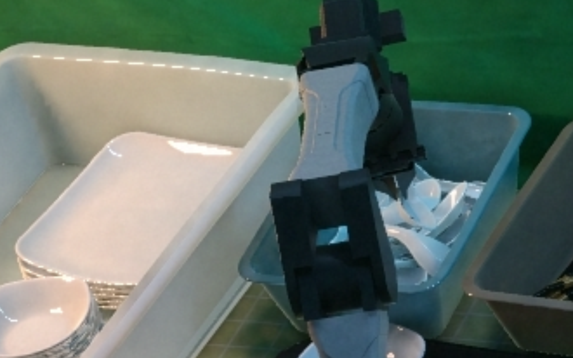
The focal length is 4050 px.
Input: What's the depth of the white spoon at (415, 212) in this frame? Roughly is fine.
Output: Approximately 4.0m.
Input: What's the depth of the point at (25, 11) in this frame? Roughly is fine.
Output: Approximately 4.4m.
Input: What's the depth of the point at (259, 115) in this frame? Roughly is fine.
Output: Approximately 4.3m.
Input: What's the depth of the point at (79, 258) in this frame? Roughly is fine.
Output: Approximately 4.2m.
